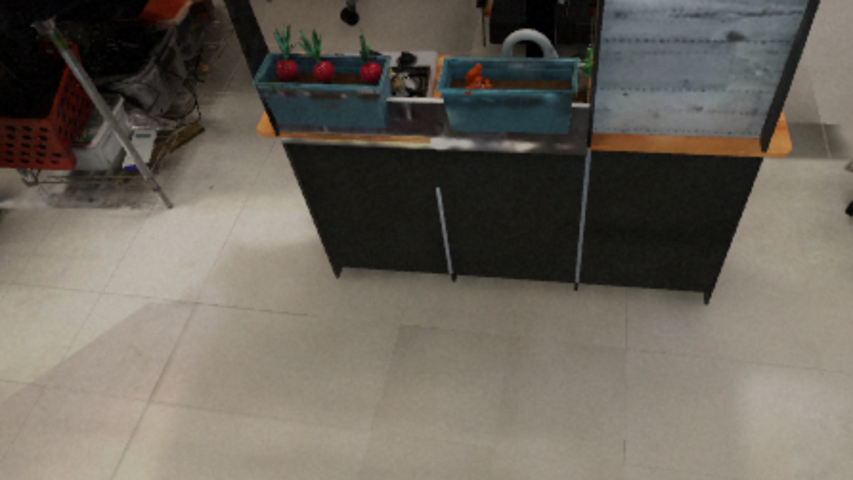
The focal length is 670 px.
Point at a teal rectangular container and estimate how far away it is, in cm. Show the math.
Location: (519, 106)
Endpoints: (441, 95), (573, 95)
Size in pixels = 573 - 441 = 132 px
Real size ≈ 24.7 cm
Distance from the camera = focal length × real size / size in pixels = 670 × 24.7 / 132 = 125.4 cm
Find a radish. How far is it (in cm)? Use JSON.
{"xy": [328, 73], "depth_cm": 132.3}
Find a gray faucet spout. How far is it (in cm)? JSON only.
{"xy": [517, 37], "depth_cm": 126.6}
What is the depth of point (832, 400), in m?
1.58
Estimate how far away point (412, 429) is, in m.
1.62
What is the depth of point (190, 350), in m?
1.81
